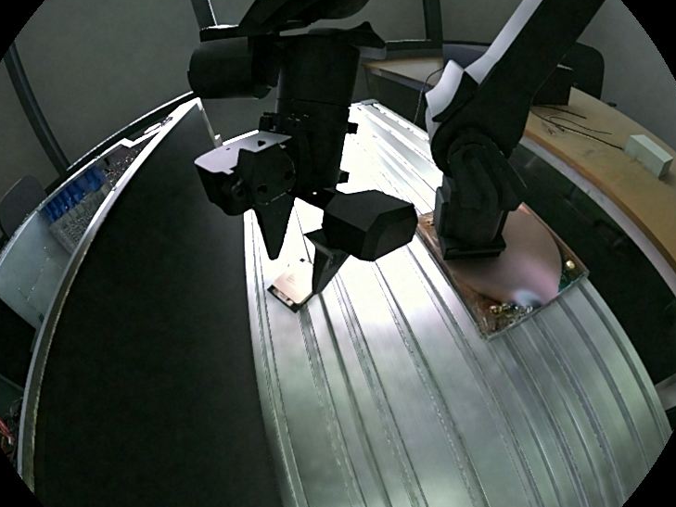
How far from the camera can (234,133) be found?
1627 millimetres

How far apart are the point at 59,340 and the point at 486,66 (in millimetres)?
250

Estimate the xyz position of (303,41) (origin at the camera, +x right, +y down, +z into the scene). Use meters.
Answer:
(-0.022, -0.138, 0.133)

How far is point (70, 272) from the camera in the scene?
0.059 metres

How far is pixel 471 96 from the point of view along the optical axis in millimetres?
128

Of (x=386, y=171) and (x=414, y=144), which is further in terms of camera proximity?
(x=414, y=144)

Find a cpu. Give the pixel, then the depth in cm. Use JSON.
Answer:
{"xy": [294, 295], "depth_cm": 24.8}

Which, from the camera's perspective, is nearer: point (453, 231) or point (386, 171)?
point (453, 231)

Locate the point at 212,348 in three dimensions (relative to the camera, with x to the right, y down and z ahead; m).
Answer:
(-0.079, 0.061, 0.148)

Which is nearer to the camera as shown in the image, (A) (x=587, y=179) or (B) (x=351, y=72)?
(B) (x=351, y=72)

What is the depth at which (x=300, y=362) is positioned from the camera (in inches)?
8.15

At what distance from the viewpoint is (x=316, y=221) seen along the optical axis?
343 millimetres

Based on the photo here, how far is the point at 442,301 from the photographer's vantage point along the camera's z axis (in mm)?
225

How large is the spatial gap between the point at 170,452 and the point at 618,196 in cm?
75.4

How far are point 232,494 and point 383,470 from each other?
104 millimetres

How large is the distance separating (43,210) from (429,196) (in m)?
0.616

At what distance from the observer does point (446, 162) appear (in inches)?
6.76

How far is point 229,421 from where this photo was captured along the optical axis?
0.419ft
